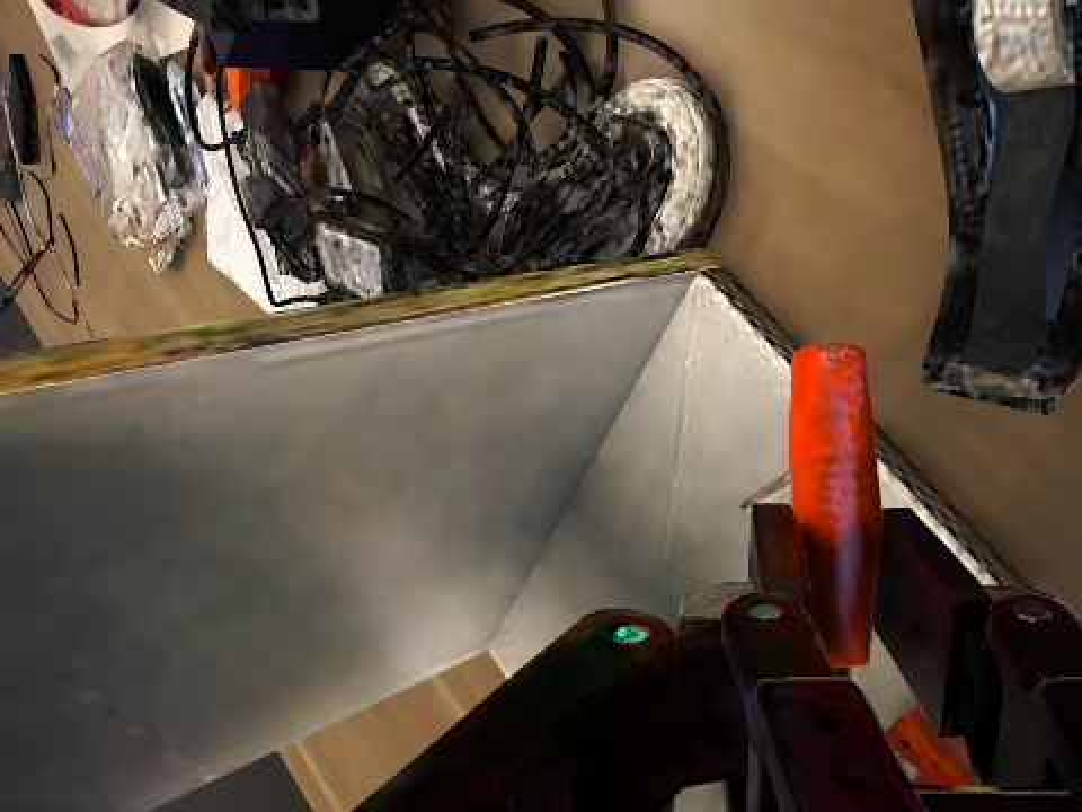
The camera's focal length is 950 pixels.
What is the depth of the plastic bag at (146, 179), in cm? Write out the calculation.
True size ~ 19.7 cm
Edge pixels: (109, 47), (171, 264)
Size in the image = sqrt((171 - 109)**2 + (264 - 47)**2) = 226 px
Depth = focal length * true size / size in the image = 950 * 19.7 / 226 = 82.8 cm
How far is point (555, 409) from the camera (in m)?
0.394
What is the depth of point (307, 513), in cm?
33.5
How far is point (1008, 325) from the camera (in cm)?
25.2
